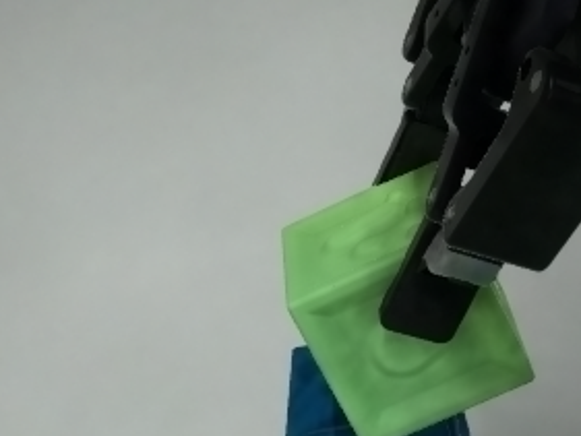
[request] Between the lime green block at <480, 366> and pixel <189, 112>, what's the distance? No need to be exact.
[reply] 54 centimetres
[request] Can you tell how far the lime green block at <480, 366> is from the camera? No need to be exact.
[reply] 43 centimetres
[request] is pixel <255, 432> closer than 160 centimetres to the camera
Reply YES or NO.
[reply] YES
